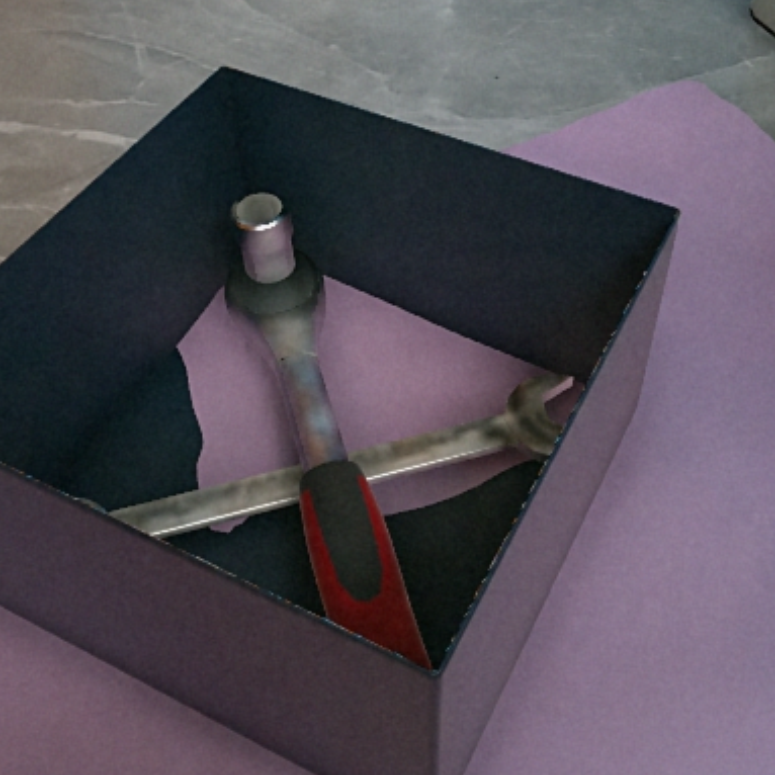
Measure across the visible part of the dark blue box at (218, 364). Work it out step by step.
True size ~ 14.0 cm
Opposite edges: (2, 261), (577, 534)
Size in pixels = sqrt((577 - 2)**2 + (534 - 261)**2) = 637 px
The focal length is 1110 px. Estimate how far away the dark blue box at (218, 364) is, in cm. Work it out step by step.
Depth = focal length * true size / size in pixels = 1110 * 14.0 / 637 = 24.4 cm
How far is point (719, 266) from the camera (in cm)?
34.0
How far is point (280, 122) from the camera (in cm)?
29.5
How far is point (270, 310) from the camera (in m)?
0.304
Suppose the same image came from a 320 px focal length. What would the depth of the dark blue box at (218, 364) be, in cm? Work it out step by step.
Depth = focal length * true size / size in pixels = 320 * 14.0 / 637 = 7.0 cm
